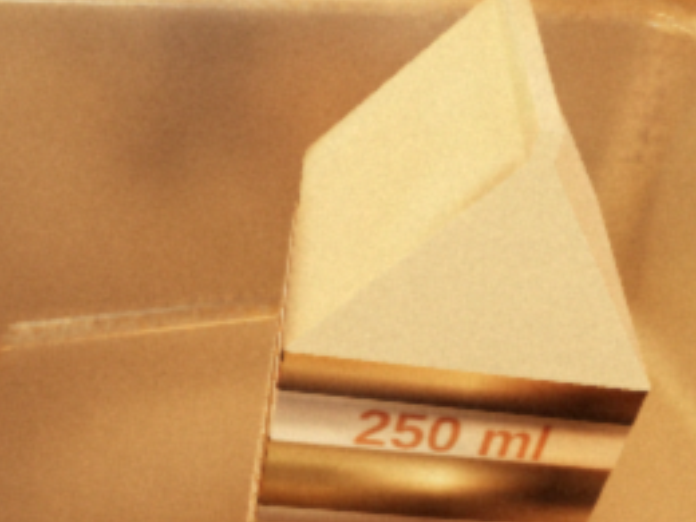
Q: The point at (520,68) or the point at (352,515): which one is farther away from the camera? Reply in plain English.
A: The point at (352,515) sits farther back.
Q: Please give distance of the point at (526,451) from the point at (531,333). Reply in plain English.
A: Just about 1.8 cm.
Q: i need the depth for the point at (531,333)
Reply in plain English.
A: Approximately 10.4 cm.
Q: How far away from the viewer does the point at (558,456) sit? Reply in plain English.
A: Depth: 11.6 cm.
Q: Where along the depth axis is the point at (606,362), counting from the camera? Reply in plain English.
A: 10.6 cm.
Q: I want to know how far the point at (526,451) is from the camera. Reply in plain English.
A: Looks like 11.5 cm.
